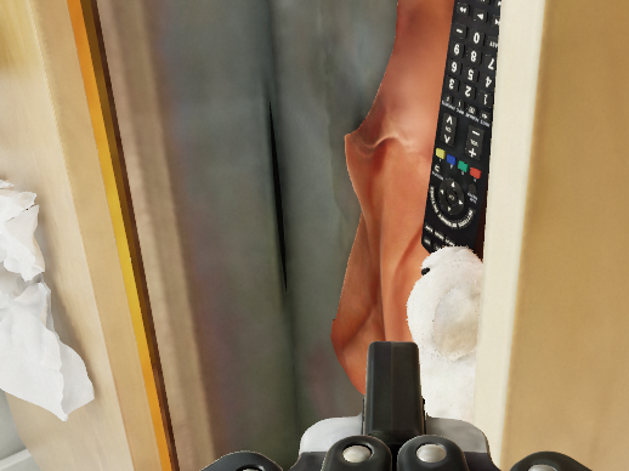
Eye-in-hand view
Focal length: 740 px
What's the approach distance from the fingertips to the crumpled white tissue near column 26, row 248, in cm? About 34 centimeters.
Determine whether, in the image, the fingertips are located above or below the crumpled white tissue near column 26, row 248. Below.
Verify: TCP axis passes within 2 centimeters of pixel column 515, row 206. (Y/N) N.
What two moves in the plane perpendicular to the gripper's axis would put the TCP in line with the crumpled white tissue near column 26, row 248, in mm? 262 millimeters to the left; 112 millimeters down.
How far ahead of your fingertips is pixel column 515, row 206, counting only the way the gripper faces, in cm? About 8 centimeters.
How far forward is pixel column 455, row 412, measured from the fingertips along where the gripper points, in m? About 0.22 meters.
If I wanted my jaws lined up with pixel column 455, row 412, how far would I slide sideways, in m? 0.04 meters to the right.
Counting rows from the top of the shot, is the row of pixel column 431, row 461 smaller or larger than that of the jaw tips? Larger.
